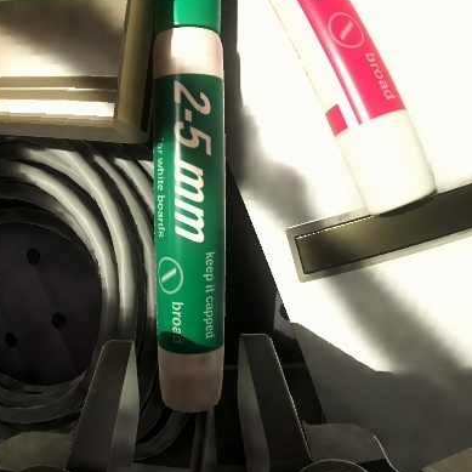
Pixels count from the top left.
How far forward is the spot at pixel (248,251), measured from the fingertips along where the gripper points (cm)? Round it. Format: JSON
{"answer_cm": 4}
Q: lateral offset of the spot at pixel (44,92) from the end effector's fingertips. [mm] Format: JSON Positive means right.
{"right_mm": -31}
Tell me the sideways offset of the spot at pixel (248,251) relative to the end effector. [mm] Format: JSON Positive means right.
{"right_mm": 18}
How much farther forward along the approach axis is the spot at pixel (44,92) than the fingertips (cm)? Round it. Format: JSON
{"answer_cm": 1}
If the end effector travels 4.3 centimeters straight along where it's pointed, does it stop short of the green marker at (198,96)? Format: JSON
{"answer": false}
